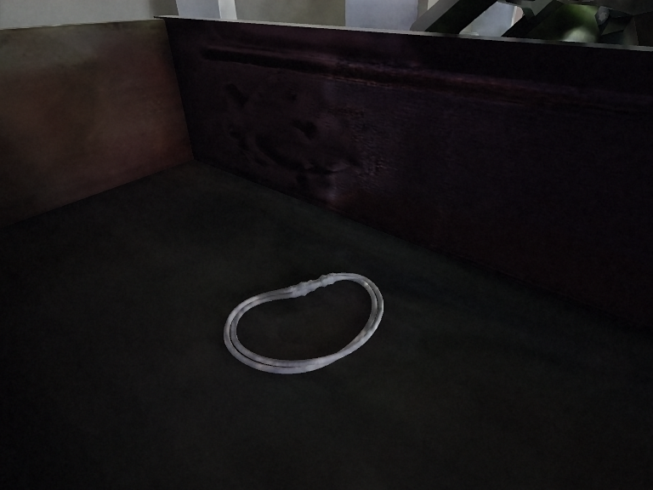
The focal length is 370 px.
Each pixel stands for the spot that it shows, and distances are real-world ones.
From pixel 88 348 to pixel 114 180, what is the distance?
13.0 cm

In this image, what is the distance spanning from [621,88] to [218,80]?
0.182 meters

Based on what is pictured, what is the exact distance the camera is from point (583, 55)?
106 mm

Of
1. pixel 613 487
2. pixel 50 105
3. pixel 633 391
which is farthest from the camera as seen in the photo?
pixel 50 105

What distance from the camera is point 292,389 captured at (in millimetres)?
111

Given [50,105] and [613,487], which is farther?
[50,105]

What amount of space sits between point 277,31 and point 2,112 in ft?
0.432

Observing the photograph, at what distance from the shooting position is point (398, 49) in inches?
5.42

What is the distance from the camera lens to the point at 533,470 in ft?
0.303

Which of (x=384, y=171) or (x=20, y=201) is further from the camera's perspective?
(x=20, y=201)

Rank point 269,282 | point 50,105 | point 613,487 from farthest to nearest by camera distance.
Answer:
point 50,105
point 269,282
point 613,487

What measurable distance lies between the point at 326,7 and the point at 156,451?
19.83 inches

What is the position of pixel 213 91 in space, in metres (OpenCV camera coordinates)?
(-0.065, -0.088, 0.213)

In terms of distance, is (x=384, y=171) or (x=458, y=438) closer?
(x=458, y=438)

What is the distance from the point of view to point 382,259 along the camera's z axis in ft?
0.536

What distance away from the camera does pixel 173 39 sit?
0.704ft

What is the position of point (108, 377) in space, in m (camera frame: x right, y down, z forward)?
(-0.067, 0.041, 0.115)

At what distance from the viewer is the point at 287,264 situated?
16.1 cm

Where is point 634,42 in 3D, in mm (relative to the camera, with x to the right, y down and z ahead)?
(132, -86, 159)

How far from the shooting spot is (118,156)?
21.8cm

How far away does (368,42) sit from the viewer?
0.143 metres

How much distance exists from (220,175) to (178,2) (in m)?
0.143
